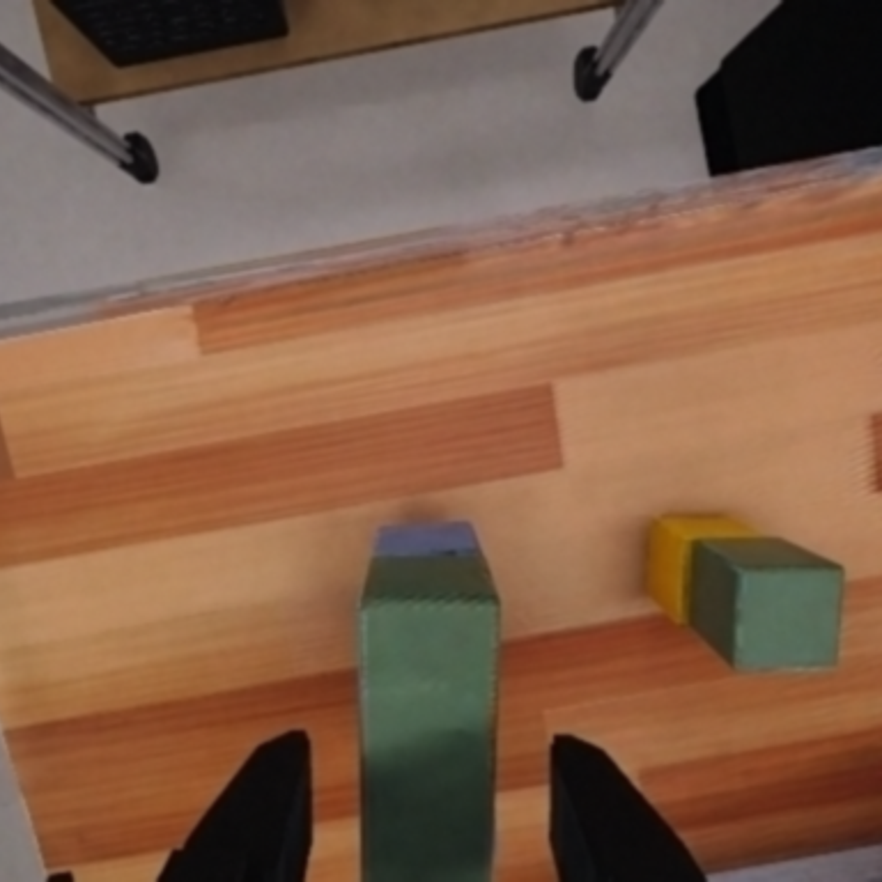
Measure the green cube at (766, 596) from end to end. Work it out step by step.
True size ≈ 3.9 cm
Endpoints: (766, 537), (766, 670)
Size in pixels = 670 - 537 = 133 px
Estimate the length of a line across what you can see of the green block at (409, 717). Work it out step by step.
True size ≈ 3.0 cm
Endpoints: (358, 717), (497, 717)
Size in pixels = 497 - 358 = 139 px
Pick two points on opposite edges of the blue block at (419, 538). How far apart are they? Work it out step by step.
True size ≈ 2.9 cm
Endpoints: (374, 538), (477, 538)
Size in pixels = 477 - 374 = 103 px
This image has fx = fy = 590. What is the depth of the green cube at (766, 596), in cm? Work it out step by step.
Distance = focal length × true size / size in pixels = 590 × 3.9 / 133 = 17.3 cm
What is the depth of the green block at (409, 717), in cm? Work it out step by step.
Distance = focal length × true size / size in pixels = 590 × 3.0 / 139 = 12.7 cm
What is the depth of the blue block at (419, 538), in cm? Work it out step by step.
Distance = focal length × true size / size in pixels = 590 × 2.9 / 103 = 16.6 cm
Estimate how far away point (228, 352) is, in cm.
20.3
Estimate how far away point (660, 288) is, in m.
0.201
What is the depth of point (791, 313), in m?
0.203
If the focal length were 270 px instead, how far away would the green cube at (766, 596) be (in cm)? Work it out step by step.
Distance = focal length × true size / size in pixels = 270 × 3.9 / 133 = 7.9 cm
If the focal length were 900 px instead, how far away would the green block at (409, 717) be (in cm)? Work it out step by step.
Distance = focal length × true size / size in pixels = 900 × 3.0 / 139 = 19.4 cm
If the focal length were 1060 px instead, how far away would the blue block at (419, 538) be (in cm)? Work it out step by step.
Distance = focal length × true size / size in pixels = 1060 × 2.9 / 103 = 29.8 cm
